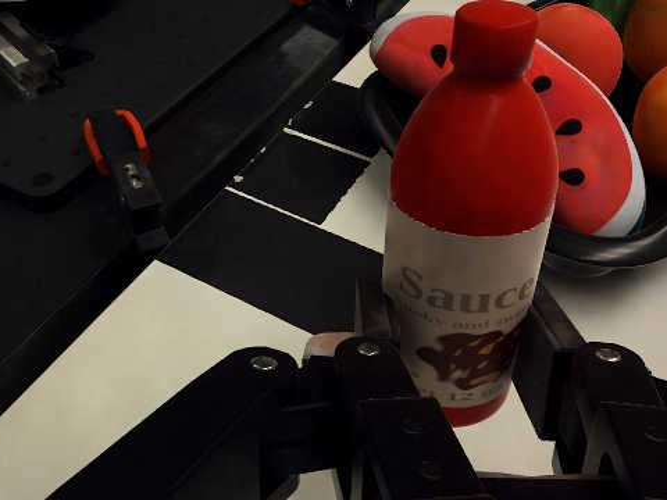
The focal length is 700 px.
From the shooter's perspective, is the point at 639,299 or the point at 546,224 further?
the point at 639,299

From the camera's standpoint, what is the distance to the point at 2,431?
223mm

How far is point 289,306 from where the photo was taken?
26.3 centimetres

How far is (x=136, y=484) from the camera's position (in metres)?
0.091

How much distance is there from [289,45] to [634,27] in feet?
0.729

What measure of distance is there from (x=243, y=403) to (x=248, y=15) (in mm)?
417

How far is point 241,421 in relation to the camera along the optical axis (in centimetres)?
10.6

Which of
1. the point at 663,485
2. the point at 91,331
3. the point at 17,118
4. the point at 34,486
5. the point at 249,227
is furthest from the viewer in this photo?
the point at 17,118

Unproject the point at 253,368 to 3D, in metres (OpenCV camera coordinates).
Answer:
(-0.014, 0.020, 0.120)

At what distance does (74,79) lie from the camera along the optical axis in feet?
1.379

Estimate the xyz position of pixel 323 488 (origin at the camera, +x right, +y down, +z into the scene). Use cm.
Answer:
(-0.3, 7.3, 21.4)

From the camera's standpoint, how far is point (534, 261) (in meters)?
0.142

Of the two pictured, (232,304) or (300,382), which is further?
(232,304)

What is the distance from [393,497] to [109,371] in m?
0.179

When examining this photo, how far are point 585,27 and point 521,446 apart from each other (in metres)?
0.191

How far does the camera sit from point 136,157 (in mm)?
324

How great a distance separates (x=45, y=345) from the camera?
312mm
